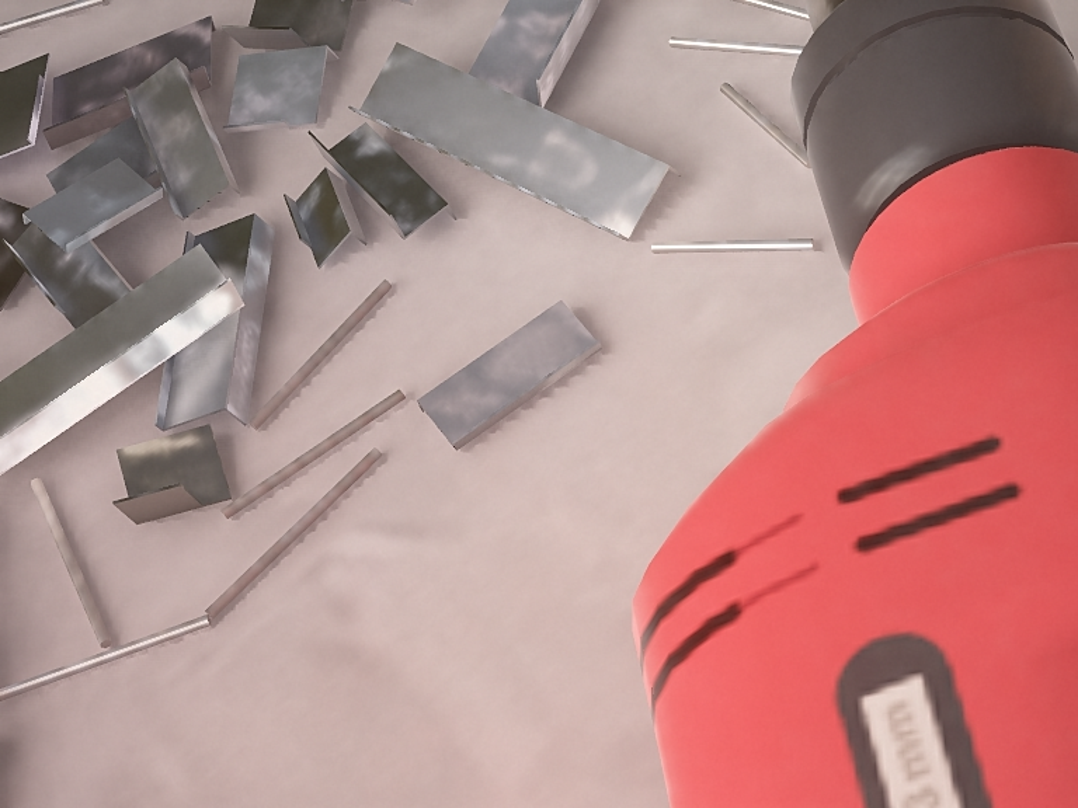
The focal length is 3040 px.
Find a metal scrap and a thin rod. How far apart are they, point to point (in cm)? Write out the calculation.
Metal scrap: at (157, 494), depth ~ 47.3 cm
Thin rod: at (309, 362), depth ~ 48.9 cm
Gap across the image ~ 3.0 cm
Depth gap = 48.9 - 47.3 = 1.6 cm
Straight-line distance = sqrt(gap across the image**2 + depth gap**2) = sqrt(3.0**2 + 1.6**2) = 3.4 cm
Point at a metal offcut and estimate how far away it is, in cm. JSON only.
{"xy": [573, 162], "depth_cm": 49.4}
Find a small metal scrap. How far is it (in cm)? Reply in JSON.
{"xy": [388, 198], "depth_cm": 50.3}
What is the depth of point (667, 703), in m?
0.36
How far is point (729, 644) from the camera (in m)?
0.35
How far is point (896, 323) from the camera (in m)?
0.37
